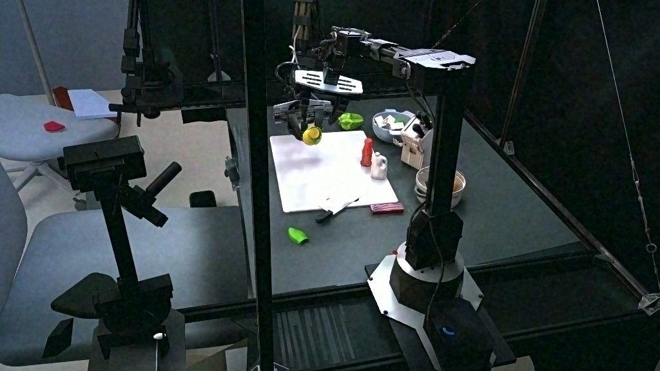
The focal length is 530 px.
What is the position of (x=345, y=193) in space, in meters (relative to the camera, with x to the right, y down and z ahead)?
(0.039, 0.020, 1.281)

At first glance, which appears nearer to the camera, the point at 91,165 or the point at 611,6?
the point at 91,165

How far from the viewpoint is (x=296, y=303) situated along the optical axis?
99.2cm

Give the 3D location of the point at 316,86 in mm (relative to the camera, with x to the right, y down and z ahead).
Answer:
(-30, -213, 1132)

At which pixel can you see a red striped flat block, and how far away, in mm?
(373, 209), 1226 mm

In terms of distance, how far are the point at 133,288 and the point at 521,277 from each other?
749 mm

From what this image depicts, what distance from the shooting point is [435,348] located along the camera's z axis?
0.858 metres

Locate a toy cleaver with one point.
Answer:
(343, 201)

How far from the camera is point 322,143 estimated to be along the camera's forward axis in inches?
58.18

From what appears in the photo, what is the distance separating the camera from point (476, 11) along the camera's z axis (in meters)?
1.559

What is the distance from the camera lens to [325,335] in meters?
0.939

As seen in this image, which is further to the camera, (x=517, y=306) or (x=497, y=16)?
(x=497, y=16)

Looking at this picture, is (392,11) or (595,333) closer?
(595,333)

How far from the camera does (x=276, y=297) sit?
0.984 meters

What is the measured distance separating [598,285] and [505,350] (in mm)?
312

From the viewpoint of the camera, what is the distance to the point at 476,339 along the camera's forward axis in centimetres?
84.7

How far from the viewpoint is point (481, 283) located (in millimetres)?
1062

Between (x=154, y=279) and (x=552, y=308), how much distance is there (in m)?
0.735

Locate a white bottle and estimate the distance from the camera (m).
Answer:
[381, 168], 1.320 m

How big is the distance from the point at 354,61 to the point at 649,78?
1067mm
